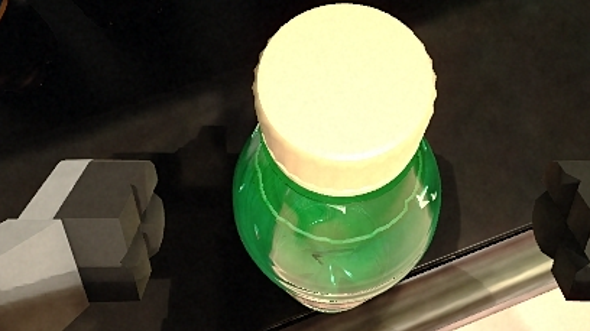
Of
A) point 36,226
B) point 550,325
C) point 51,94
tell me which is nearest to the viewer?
point 36,226

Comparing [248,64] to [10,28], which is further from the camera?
[248,64]

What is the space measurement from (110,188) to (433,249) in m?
0.25

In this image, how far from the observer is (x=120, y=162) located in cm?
8.8

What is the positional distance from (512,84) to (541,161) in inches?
2.13

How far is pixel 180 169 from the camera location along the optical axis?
1.086ft

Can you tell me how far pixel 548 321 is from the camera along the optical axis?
878 mm

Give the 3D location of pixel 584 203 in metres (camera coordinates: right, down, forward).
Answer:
(0.043, 0.006, 0.077)

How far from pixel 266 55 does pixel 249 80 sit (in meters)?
0.27

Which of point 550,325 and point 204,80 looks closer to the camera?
point 204,80

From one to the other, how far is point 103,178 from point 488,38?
320 mm

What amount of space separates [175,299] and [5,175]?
0.451 ft

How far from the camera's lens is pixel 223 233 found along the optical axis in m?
0.32

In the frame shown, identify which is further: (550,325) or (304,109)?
(550,325)

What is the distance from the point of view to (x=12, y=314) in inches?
2.92

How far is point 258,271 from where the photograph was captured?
1.017 ft

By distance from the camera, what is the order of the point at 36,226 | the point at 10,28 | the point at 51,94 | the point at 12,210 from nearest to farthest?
the point at 36,226
the point at 10,28
the point at 12,210
the point at 51,94

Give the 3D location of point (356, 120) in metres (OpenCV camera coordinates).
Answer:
(0.009, -0.007, 0.080)

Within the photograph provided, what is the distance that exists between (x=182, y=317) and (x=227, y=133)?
11.3 cm

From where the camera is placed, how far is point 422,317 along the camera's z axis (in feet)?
1.03

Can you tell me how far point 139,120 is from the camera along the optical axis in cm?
34.3

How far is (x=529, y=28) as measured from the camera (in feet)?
1.13

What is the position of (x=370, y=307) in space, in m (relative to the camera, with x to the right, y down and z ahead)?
(0.044, 0.081, 0.305)
